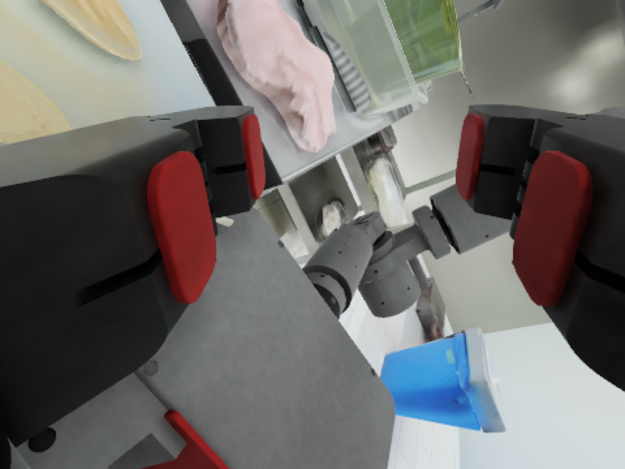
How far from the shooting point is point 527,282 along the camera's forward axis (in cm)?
8.0

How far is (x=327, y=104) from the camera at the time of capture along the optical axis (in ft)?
1.279

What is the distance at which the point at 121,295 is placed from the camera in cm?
6.6

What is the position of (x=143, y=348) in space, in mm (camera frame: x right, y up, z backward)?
(-34, -23, -73)

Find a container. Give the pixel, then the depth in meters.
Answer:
(445,12), 0.504 meters

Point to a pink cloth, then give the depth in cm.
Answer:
[254, 41], 27.9 cm

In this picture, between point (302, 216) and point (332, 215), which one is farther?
point (332, 215)

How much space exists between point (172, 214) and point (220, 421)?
97 mm

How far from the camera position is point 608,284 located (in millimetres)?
57

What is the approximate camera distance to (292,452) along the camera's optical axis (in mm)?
151

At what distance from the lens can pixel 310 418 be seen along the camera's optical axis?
0.167 metres

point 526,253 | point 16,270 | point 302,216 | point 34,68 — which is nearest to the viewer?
point 16,270

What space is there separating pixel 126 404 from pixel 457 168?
0.160 m

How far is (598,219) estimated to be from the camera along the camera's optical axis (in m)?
0.057

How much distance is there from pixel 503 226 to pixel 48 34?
35.0 centimetres

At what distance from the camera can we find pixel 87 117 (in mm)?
134

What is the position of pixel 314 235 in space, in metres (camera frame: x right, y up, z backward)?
(0.016, -0.003, -1.526)

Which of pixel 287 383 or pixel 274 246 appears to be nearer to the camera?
pixel 287 383

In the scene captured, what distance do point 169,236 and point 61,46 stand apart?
11.3 centimetres
